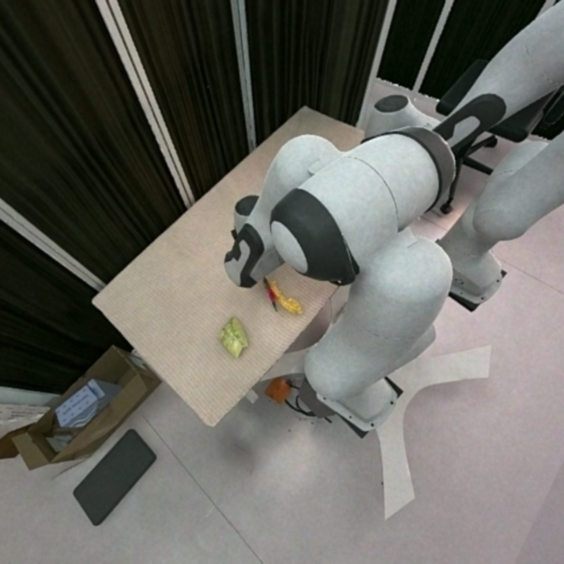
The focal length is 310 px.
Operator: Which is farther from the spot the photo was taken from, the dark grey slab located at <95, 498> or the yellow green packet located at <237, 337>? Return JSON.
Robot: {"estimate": "dark grey slab"}
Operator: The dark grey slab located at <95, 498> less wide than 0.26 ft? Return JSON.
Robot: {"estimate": false}
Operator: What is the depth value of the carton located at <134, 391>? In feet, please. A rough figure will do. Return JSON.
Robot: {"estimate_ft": 5}
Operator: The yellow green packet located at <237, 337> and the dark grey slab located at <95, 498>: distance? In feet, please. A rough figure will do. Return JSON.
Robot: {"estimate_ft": 4}
